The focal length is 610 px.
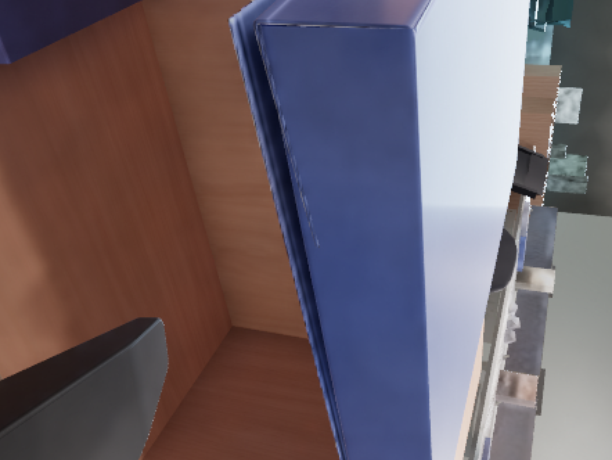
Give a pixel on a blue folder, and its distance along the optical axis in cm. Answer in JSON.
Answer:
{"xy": [407, 262], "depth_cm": 15.9}

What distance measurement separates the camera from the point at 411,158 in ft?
0.454

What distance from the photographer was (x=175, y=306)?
86.1cm

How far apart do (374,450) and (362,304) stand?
0.081 m

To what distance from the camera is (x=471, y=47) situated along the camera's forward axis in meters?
0.190

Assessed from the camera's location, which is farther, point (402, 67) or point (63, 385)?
point (402, 67)

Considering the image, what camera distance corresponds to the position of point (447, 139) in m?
0.169

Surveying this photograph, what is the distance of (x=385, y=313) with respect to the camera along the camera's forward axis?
6.90 inches

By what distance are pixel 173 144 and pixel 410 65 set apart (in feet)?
2.385

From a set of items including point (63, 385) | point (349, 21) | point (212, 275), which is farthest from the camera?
point (212, 275)

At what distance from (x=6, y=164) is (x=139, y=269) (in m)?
0.232

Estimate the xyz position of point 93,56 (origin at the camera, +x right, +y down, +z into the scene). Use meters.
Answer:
(-0.223, -0.183, 0.674)

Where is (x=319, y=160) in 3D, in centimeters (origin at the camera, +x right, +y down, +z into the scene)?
(0.3, -1.7, 14.9)

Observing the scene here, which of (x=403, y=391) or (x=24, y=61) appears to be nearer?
(x=403, y=391)

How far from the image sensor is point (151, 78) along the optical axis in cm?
76.6

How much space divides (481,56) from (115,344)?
0.168 m

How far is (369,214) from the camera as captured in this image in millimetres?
154

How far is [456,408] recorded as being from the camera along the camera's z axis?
0.272 meters
